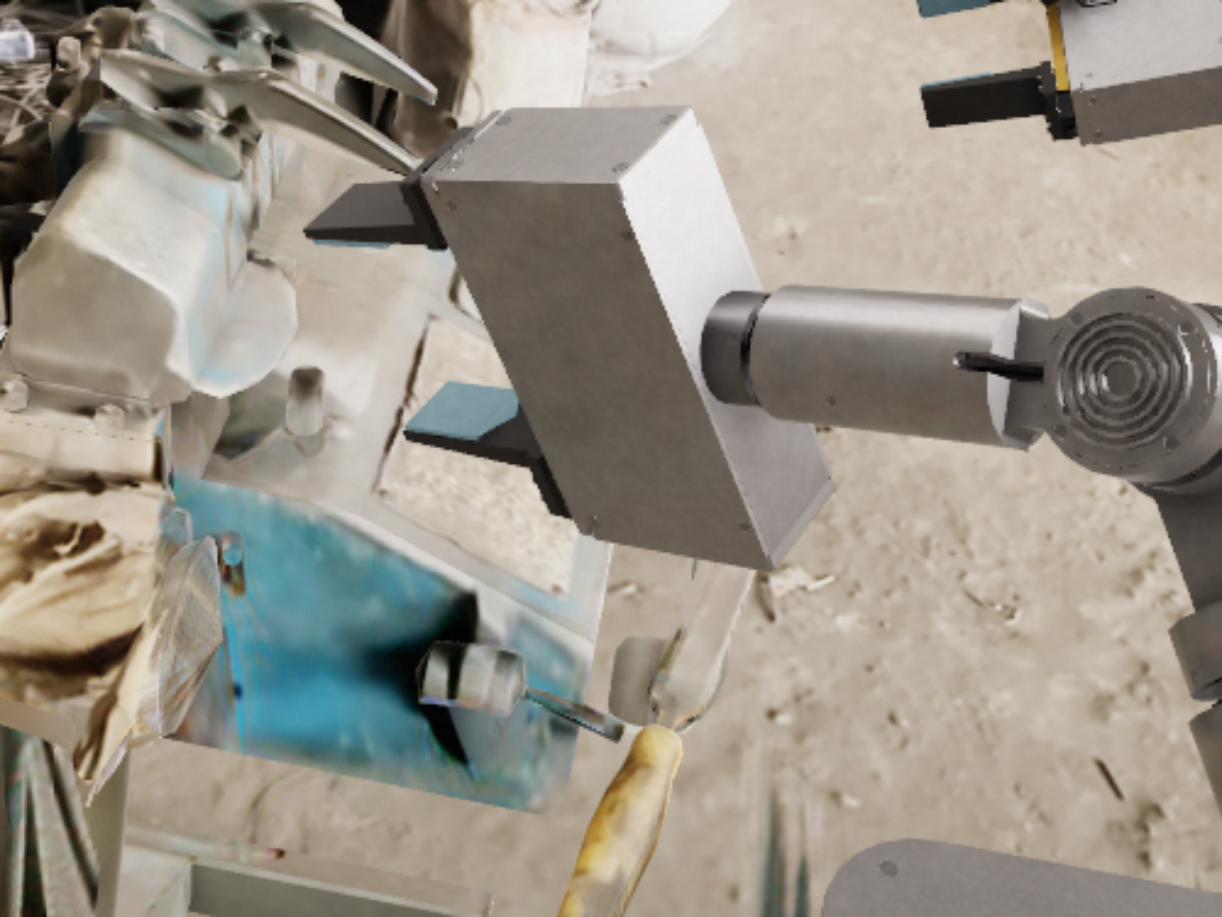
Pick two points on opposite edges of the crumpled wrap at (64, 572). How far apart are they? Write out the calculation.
Actual size ≈ 12.4 cm
Opposite edges: (48, 740), (79, 430)
Size in the image = √((79 − 48)² + (740 − 430)²) = 312 px
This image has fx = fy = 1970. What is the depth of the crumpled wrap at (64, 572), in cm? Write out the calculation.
Distance = focal length × actual size / size in the image = 1970 × 12.4 / 312 = 78.3 cm
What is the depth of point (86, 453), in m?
0.799
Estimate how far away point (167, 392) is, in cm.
79.6
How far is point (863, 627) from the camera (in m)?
2.030
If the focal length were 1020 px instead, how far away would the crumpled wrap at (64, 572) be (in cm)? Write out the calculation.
Distance = focal length × actual size / size in the image = 1020 × 12.4 / 312 = 40.5 cm
